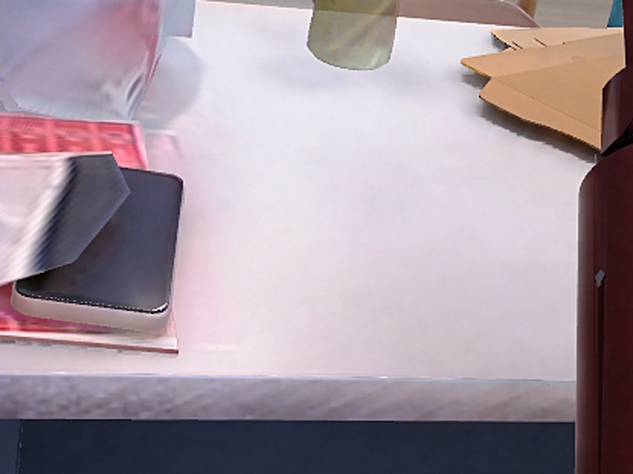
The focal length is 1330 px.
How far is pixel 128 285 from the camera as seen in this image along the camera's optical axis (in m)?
0.65

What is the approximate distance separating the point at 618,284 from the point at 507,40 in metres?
0.89

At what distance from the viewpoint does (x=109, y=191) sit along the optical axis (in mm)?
705

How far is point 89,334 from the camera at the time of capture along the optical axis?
63.2cm

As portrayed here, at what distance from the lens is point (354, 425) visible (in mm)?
1304

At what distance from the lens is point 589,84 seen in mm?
1053

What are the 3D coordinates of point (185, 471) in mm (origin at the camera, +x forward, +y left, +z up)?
(1283, 124, -220)

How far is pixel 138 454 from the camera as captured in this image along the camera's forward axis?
49.63 inches

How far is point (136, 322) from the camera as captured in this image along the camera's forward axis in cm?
63.7

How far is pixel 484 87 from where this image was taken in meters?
1.01

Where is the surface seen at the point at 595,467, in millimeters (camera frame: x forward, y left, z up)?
(266, -54, -44)

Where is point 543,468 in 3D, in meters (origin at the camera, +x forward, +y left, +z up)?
(1.386, -0.228, -0.232)

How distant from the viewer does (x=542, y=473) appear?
1389 mm
